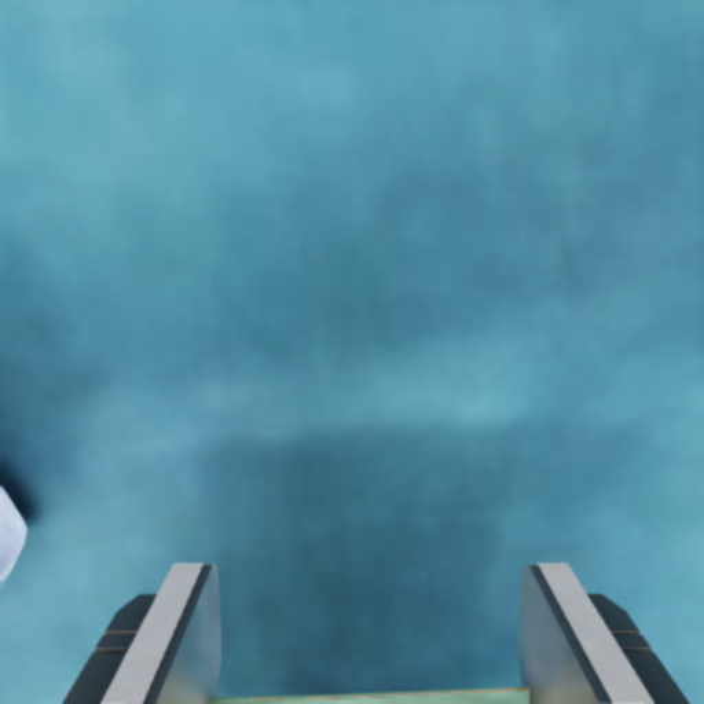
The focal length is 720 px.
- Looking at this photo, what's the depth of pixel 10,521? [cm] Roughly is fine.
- Looks like 16 cm.
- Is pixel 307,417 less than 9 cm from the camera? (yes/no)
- No
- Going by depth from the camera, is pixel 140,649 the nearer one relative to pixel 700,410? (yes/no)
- Yes
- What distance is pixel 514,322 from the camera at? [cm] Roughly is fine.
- I'd say 16 cm.
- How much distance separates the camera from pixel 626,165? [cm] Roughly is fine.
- Estimated at 16 cm.
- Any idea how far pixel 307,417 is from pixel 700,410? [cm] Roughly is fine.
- About 9 cm.
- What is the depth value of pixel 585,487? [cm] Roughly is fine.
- About 17 cm from the camera.
